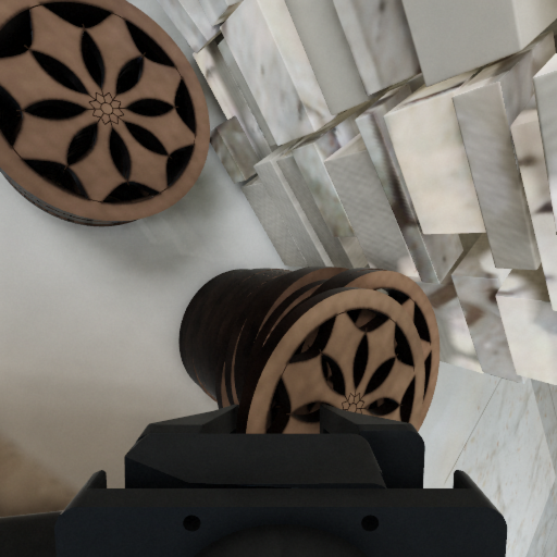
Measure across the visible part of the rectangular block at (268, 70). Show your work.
True size ~ 5.0 cm
Opposite edges: (246, 82), (305, 53)
Size in the image = sqrt((305 - 246)**2 + (82 - 53)**2) = 66 px
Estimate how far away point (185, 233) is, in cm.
32.6
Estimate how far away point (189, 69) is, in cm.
23.9
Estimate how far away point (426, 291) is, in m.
0.30
